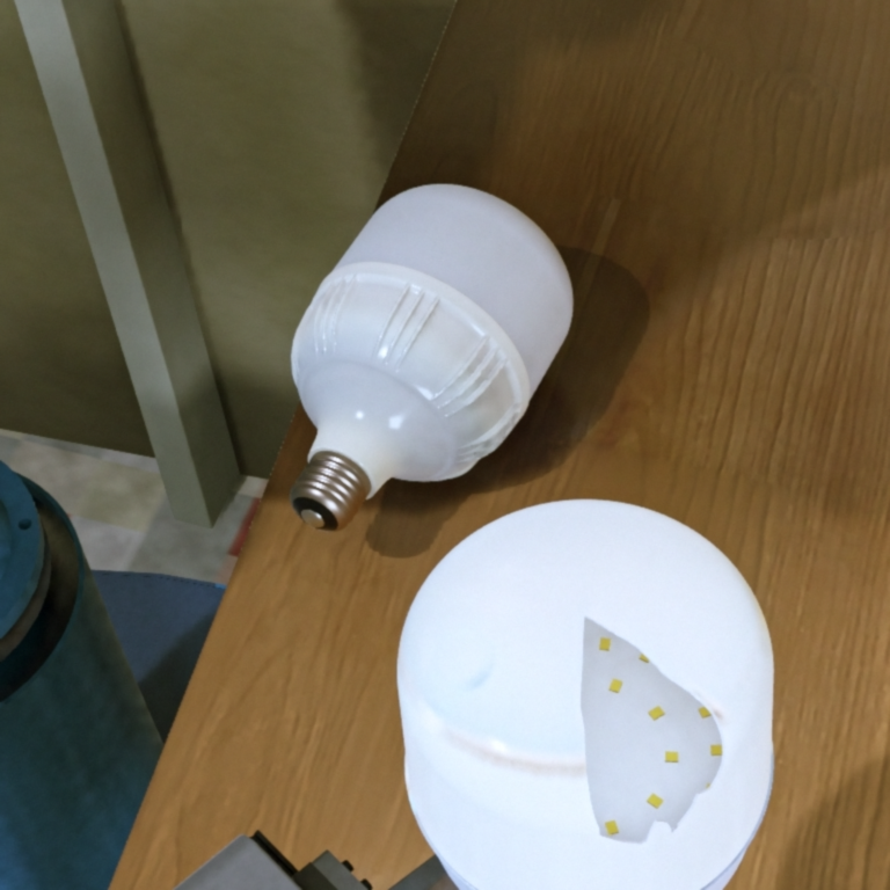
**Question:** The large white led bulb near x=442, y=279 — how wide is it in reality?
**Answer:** Roughly 95mm.

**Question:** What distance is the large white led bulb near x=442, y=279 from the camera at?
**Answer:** Roughly 841mm.

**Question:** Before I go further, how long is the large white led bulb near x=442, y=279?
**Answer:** Roughly 152mm.

